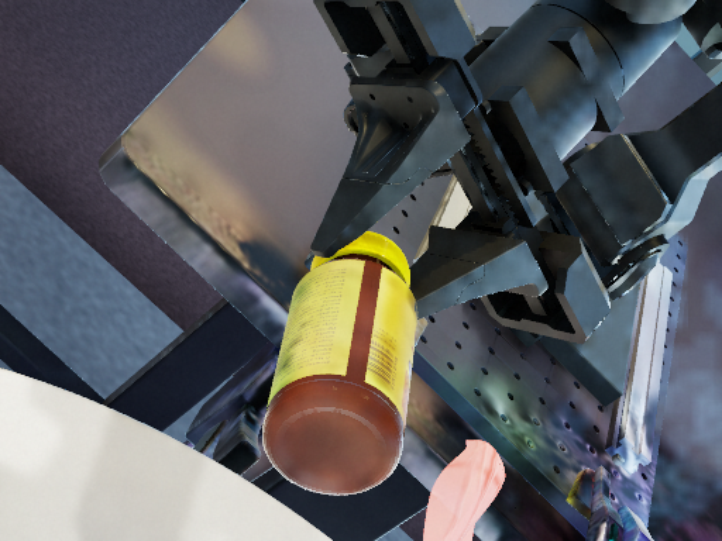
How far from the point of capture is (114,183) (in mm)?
869

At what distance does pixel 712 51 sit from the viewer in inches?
26.91

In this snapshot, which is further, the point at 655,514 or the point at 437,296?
the point at 655,514

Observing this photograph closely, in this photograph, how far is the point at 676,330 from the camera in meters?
1.26

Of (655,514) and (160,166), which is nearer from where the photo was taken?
(160,166)

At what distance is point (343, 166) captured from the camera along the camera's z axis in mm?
1025

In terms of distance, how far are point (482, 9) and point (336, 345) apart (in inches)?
35.50

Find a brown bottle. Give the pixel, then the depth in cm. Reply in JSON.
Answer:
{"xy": [368, 361], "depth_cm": 51.4}

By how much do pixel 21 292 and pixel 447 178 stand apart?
1.40 meters

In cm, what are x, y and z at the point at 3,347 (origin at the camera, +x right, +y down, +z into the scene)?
(-50.1, 10.8, 205.1)

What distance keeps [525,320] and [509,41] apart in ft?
0.42

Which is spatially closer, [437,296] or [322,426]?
[322,426]

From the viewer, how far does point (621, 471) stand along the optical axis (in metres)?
1.03

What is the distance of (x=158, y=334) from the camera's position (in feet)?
8.29

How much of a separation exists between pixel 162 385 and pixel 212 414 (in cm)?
111.5

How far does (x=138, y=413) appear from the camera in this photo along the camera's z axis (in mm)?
2040

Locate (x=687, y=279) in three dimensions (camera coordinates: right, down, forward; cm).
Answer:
(29.9, 0.8, 134.2)

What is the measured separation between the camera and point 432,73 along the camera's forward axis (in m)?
0.58
